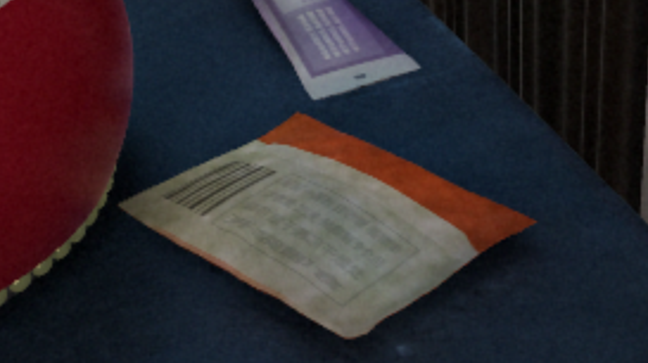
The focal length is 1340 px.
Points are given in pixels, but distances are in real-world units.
| dist point (103, 172) to point (426, 17) | 9 inches |
| estimated depth of point (103, 172) | 18 inches |
| depth reading for point (122, 162) | 21 inches |
| shallower of point (426, 17) and point (224, 349) | Point (224, 349) |
| point (122, 162) / point (430, 264) distance | 6 inches |
| point (497, 236) z-depth | 18 inches |
